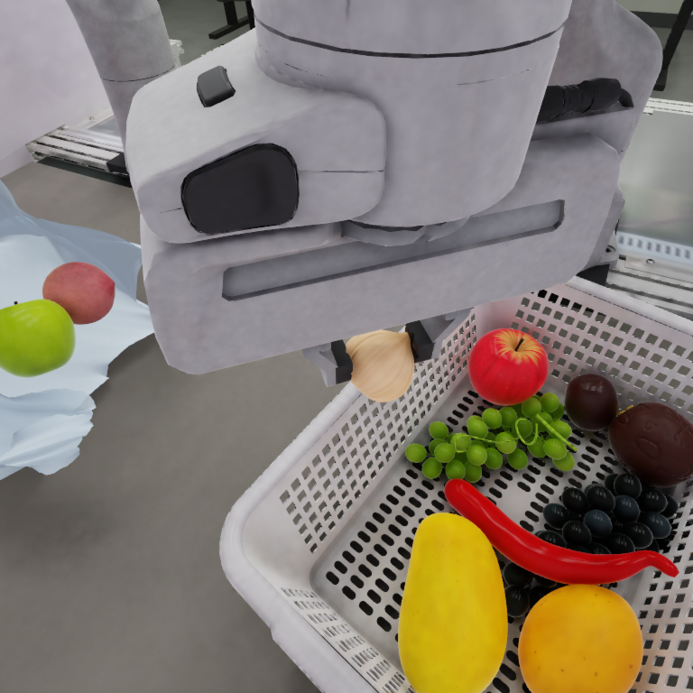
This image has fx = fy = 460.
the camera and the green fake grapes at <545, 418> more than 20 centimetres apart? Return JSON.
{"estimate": true}

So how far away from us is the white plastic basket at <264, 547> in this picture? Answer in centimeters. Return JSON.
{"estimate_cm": 28.7}

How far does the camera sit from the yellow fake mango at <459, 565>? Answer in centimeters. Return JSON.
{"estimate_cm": 29.3}

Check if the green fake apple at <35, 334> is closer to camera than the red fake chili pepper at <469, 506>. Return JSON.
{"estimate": false}

